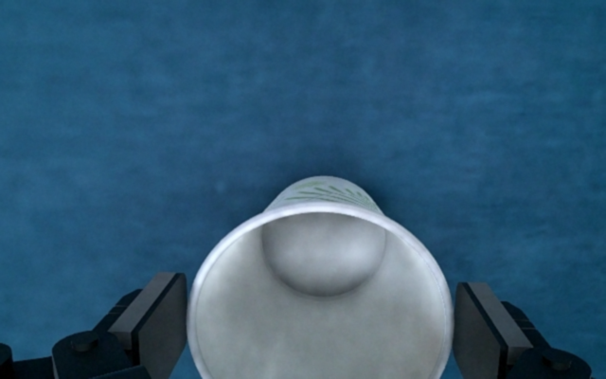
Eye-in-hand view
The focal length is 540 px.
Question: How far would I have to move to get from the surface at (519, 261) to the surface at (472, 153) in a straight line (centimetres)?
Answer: Approx. 5.0 cm.

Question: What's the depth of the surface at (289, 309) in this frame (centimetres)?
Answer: Approx. 21.1 cm.

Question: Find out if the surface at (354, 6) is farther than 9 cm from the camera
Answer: Yep.

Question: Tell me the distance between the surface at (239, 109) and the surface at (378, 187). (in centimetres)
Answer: Approx. 6.5 cm.

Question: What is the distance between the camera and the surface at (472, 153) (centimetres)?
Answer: Approx. 21.5 cm.

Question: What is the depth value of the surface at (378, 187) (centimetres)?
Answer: Approx. 22.0 cm.

